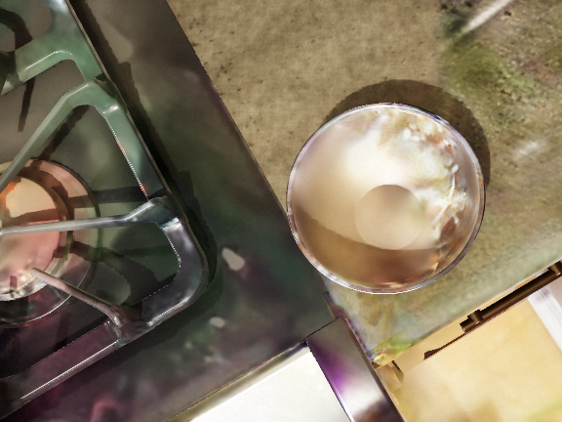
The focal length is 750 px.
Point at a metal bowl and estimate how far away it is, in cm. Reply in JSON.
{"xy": [402, 184], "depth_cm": 53.2}
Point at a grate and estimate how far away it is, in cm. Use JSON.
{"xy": [124, 327], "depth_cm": 48.6}
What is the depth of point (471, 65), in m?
0.550
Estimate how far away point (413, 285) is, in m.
0.457
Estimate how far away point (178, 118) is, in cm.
56.6
